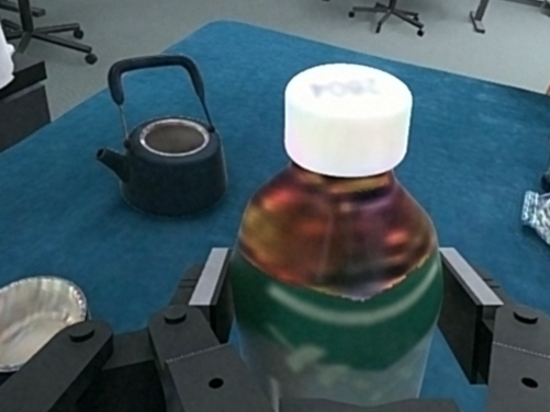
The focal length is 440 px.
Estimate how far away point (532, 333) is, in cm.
9.3
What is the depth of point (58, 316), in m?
0.283
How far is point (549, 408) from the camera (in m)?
0.067
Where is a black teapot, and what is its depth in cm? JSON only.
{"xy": [181, 182], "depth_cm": 36.5}
